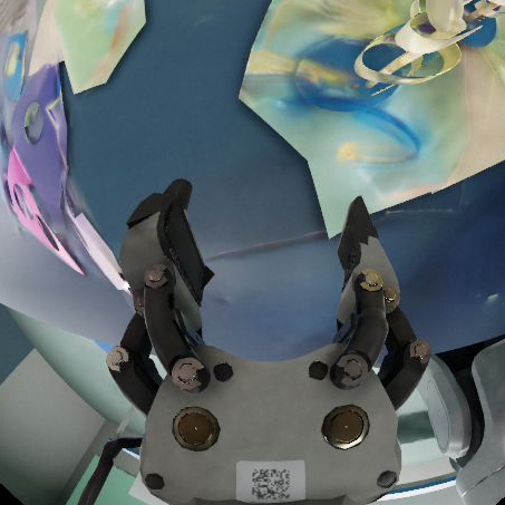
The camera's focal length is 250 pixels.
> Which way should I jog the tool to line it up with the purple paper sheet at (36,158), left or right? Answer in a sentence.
To reach the purple paper sheet at (36,158), the hand has to go left.
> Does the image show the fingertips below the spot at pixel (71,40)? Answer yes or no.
Yes.
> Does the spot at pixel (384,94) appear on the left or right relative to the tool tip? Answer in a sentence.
To bring the tool in line with the spot at pixel (384,94), nudge it right.
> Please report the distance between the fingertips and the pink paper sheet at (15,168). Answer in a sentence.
The gap between the jaw tips and the pink paper sheet at (15,168) is about 15.1 inches.
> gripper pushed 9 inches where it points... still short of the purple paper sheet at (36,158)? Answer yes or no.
no
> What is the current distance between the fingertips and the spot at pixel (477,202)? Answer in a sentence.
Distance from the claw tips to the spot at pixel (477,202) is estimated at 6.7 inches.
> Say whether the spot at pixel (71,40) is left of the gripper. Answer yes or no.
yes
